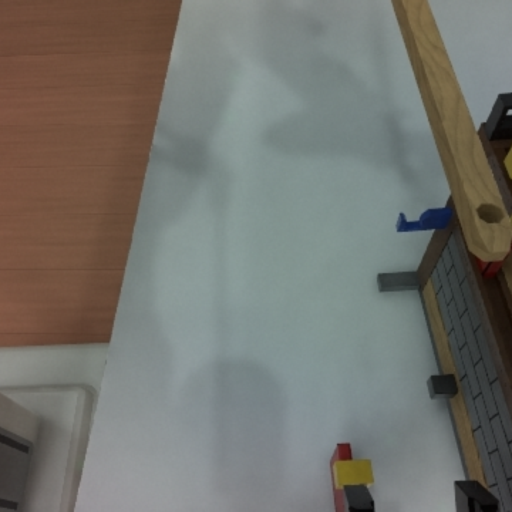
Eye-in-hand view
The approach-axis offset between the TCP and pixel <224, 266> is 0.272 meters.
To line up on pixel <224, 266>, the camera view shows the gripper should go up.
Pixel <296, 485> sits 0.194 meters from the gripper's fingertips.
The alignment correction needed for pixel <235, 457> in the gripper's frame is 0.076 meters to the left and 0.052 meters down.
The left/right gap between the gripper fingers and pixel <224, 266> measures 0.091 meters to the left.
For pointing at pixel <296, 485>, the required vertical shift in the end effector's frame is down.
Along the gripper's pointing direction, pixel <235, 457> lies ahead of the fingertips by 0.190 meters.
